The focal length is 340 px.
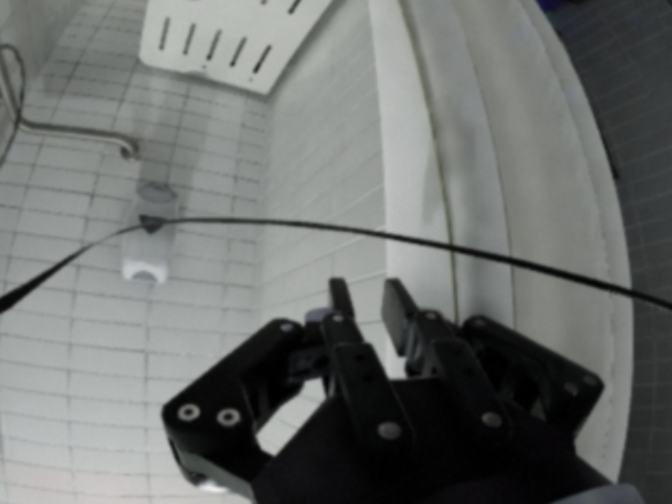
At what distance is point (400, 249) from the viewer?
19.2 centimetres

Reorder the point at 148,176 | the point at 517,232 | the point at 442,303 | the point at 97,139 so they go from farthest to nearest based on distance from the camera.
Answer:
the point at 148,176 > the point at 97,139 > the point at 517,232 > the point at 442,303

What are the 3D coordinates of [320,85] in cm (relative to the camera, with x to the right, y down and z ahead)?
(-3.6, -45.8, 86.7)

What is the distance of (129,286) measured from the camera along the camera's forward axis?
848 mm

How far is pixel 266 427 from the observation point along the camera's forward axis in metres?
0.808

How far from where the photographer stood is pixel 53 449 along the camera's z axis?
1.949ft

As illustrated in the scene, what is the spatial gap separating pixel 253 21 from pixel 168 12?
0.275 meters

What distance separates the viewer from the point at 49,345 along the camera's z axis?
26.60 inches

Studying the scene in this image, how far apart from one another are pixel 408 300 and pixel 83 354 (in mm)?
959

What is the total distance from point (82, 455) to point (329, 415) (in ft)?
3.373

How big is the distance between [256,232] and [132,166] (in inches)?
18.33

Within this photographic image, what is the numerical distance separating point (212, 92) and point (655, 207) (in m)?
1.629

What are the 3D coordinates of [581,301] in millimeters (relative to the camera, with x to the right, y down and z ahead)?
(156, 28, 177)

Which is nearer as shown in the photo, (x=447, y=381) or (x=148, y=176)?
(x=447, y=381)

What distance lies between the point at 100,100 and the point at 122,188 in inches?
14.26

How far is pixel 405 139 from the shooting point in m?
0.196

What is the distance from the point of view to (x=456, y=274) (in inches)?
5.96

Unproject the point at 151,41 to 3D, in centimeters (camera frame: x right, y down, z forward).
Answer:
(-61.1, -73.8, 90.3)

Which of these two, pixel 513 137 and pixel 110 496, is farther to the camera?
pixel 110 496

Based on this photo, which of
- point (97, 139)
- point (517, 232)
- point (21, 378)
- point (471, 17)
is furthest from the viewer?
point (97, 139)

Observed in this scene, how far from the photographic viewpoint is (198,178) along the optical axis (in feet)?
3.423

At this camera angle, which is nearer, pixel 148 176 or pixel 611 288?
pixel 611 288

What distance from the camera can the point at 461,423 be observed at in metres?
0.072
